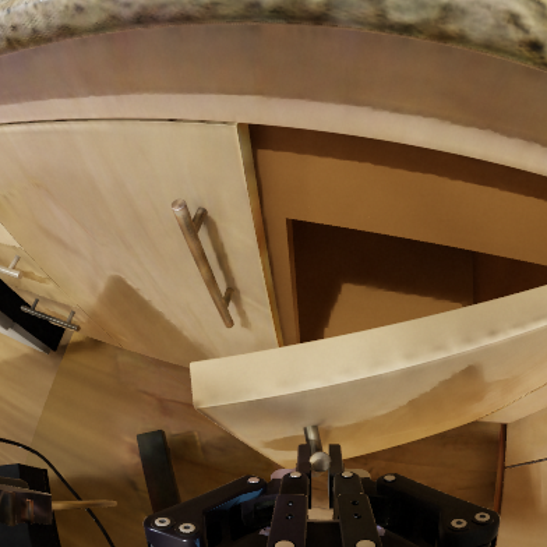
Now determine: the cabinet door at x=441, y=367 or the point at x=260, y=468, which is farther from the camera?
The point at x=260, y=468

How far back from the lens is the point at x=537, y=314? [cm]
13.8 cm

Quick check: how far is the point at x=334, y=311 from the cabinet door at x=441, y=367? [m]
0.692 m

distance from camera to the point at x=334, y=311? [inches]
33.0 in

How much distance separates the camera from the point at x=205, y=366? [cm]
14.2 cm

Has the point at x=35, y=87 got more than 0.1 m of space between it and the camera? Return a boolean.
True

